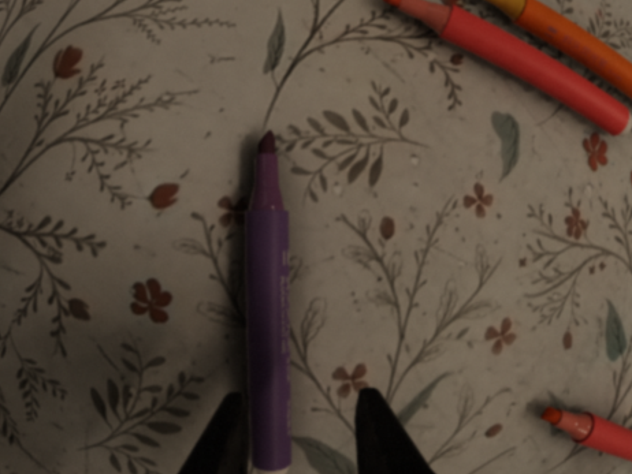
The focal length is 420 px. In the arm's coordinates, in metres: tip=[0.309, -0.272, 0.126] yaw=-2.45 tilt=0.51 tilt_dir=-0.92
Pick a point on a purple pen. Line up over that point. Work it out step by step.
Purple pen: pixel (272, 433)
Spot straight below the gripper: (297, 355)
Error right in the image: about -0.008 m
Error up in the image: about -0.024 m
Image right, in the arm's axes = (cos(yaw), sin(yaw)) = (cos(-2.45), sin(-2.45)) = (-0.770, -0.638)
Image up, in the arm's axes = (-sin(yaw), cos(yaw)) = (0.638, -0.770)
Move = error right * image right + error up * image up = -0.008 * (-0.770, -0.638) + (-0.024) * (0.638, -0.770) = (-0.009, 0.024) m
Goal = tip + move = (0.309, -0.272) + (-0.009, 0.024) = (0.300, -0.248) m
Distance to move = sqrt((-0.009)^2 + 0.024^2) = 0.026 m
Lined up before the move (within 0.02 m)? 0.026 >= 0.02, so no
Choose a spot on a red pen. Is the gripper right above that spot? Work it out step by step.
Red pen: pixel (551, 77)
Spot straight below the gripper: (297, 355)
Error right in the image: about 0.103 m
Error up in the image: about 0.104 m
Image right, in the arm's axes = (cos(yaw), sin(yaw)) = (cos(-2.45), sin(-2.45)) = (-0.770, -0.638)
Image up, in the arm's axes = (-sin(yaw), cos(yaw)) = (0.638, -0.770)
Move = error right * image right + error up * image up = 0.103 * (-0.770, -0.638) + 0.104 * (0.638, -0.770) = (-0.013, -0.146) m
Goal = tip + move = (0.309, -0.272) + (-0.013, -0.146) = (0.296, -0.418) m
Distance to move = sqrt((-0.013)^2 + (-0.146)^2) = 0.147 m
Lined up (within 0.02 m)? 0.147 >= 0.02, so no
